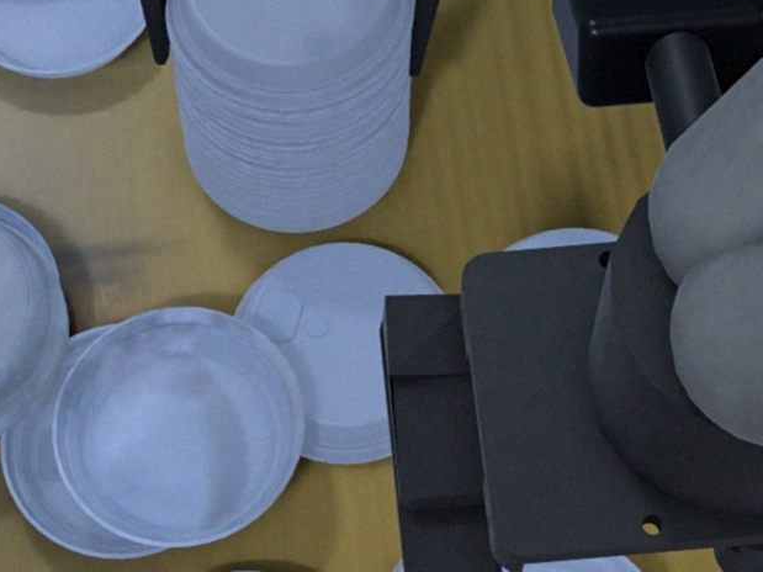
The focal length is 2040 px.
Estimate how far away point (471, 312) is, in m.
0.42
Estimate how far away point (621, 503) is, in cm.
40.1
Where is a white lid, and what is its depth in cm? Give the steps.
Location: (169, 473)
Opposite edges: (65, 483), (292, 370)
Span in the image = sqrt((292 - 65)**2 + (483 - 370)**2) = 254 px
Real span ~ 8.5 cm
Distance from the camera = focal length * real span / span in the image = 2040 * 8.5 / 254 = 68.3 cm
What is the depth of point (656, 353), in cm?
36.8
